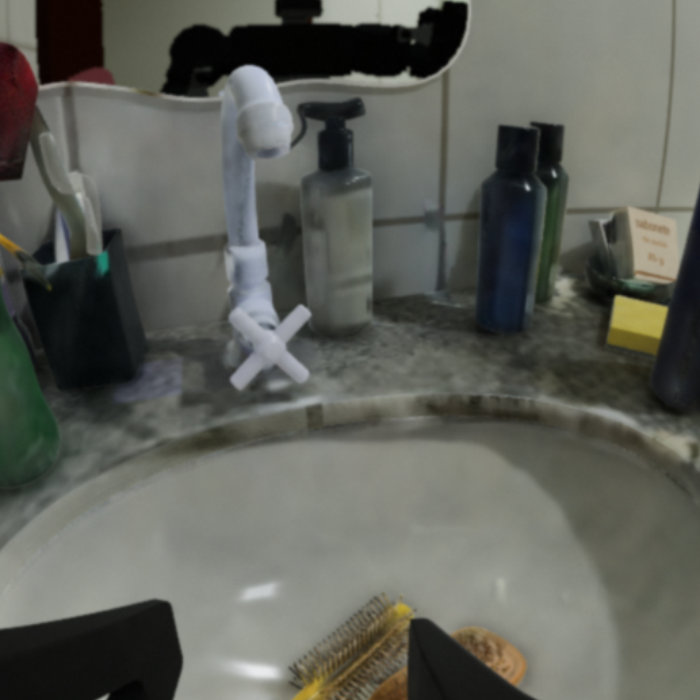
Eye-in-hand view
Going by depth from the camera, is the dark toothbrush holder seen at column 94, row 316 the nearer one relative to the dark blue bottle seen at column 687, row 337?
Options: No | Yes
No
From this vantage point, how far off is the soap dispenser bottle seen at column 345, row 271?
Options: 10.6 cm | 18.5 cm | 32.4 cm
32.4 cm
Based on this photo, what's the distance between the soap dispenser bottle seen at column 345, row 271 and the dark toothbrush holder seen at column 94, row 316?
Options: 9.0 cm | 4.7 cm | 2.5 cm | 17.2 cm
17.2 cm
